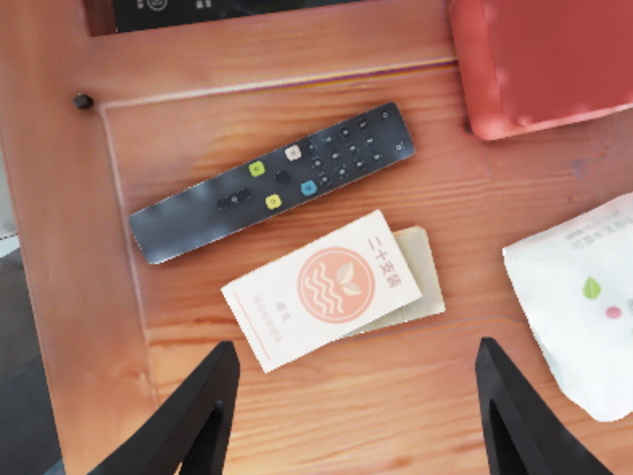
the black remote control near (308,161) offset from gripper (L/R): left 3 cm
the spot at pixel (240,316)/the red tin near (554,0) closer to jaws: the spot at pixel (240,316)
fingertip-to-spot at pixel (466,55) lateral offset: right 6 cm
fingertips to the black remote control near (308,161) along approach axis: 15 cm
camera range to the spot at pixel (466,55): 24 cm
